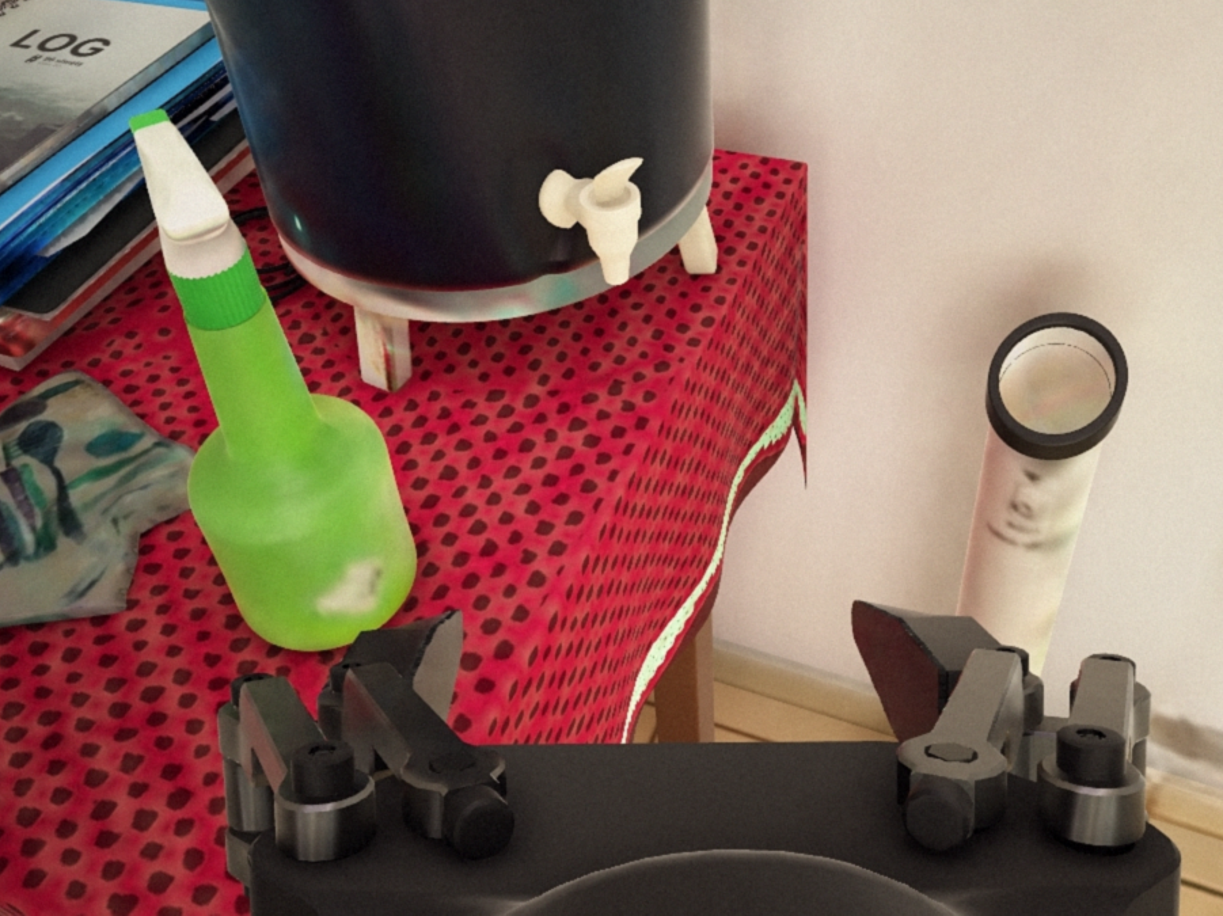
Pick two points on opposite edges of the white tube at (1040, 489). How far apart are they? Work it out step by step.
Actual size ≈ 7.2 cm
Edges: (980, 471), (1085, 503)
Apparent size = √((1085 − 980)² + (503 − 471)²) = 110 px
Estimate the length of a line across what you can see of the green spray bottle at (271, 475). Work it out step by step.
Actual size ≈ 8.1 cm
Edges: (188, 503), (383, 438)
Apparent size = √((383 − 188)² + (503 − 438)²) = 206 px
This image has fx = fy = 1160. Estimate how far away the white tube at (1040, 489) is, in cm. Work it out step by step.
Distance from the camera = focal length × actual size / apparent size = 1160 × 7.2 / 110 = 75.9 cm
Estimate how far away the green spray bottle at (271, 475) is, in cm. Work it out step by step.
Distance from the camera = focal length × actual size / apparent size = 1160 × 8.1 / 206 = 45.6 cm
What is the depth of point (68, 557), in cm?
55.3
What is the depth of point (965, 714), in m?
0.131
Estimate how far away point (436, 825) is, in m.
0.117
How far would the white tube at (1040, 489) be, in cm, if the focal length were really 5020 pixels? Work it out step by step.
Distance from the camera = focal length × actual size / apparent size = 5020 × 7.2 / 110 = 328.6 cm
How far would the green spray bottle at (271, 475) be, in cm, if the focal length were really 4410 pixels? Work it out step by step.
Distance from the camera = focal length × actual size / apparent size = 4410 × 8.1 / 206 = 173.4 cm
